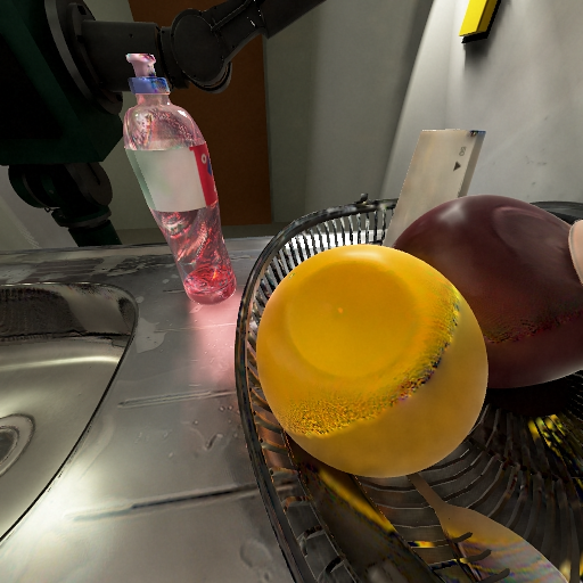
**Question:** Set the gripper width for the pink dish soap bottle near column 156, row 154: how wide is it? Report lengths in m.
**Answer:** Roughly 0.062 metres

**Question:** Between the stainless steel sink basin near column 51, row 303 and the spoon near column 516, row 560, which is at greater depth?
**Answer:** The stainless steel sink basin

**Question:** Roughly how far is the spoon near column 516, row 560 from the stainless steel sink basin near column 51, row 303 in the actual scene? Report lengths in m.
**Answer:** Roughly 0.529 metres

